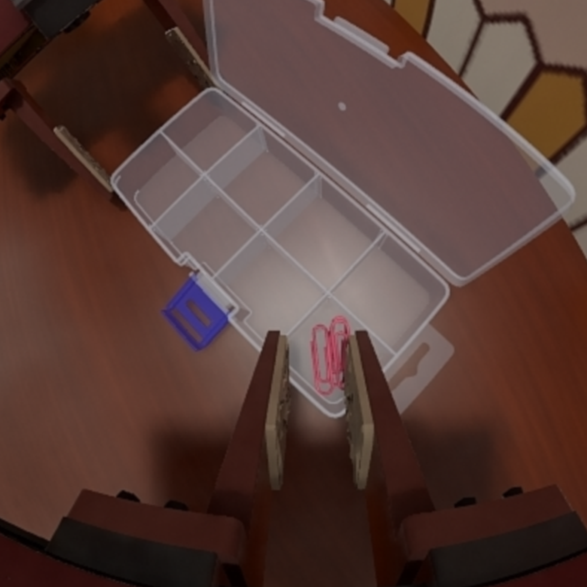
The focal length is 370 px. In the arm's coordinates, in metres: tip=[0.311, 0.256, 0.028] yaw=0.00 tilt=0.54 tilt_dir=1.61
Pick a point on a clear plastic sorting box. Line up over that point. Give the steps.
Clear plastic sorting box: at (447, 172)
Where the gripper would land: (318, 359)
Error right in the image ≈ 0.037 m
Error up in the image ≈ 0.052 m
Image right, in the arm's axes = (cos(yaw), sin(yaw)) = (cos(0.00), sin(0.00)) = (1.000, 0.000)
Image up, in the arm's axes = (-sin(yaw), cos(yaw)) = (0.000, 1.000)
Move = error right * image right + error up * image up = 0.037 * (1.000, 0.000) + 0.052 * (0.000, 1.000) = (0.037, 0.052) m
Target = tip + move = (0.311, 0.256) + (0.037, 0.052) = (0.348, 0.308) m
Distance to move = sqrt(0.037^2 + 0.052^2) = 0.064 m
Lined up to begin with (within 0.02 m)? 0.064 >= 0.02, so no
